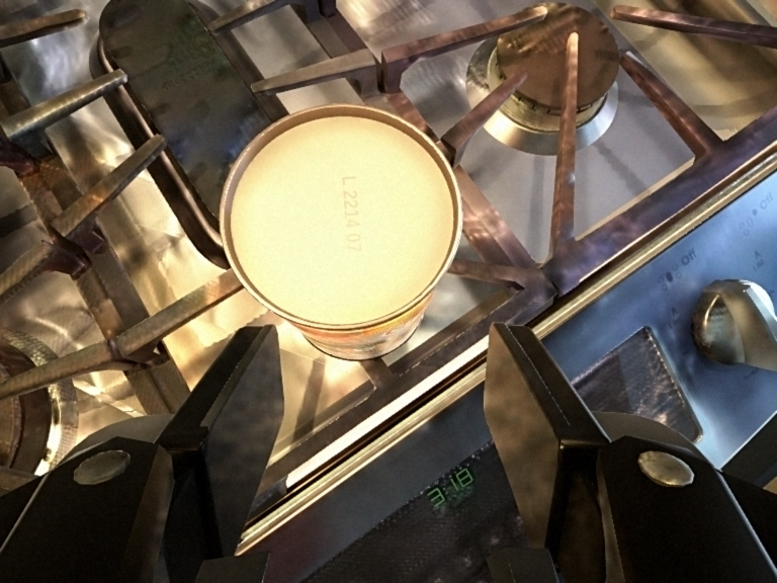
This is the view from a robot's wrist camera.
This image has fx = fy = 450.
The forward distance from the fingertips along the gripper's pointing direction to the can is 6 centimetres.
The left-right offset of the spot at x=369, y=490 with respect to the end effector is 1 centimetre left.
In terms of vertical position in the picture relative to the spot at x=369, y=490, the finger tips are further up.
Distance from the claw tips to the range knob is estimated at 25 centimetres.
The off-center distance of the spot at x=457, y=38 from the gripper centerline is 4 centimetres right.
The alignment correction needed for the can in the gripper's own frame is 0 centimetres left and 2 centimetres up.
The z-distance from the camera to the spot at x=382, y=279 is 14 centimetres.
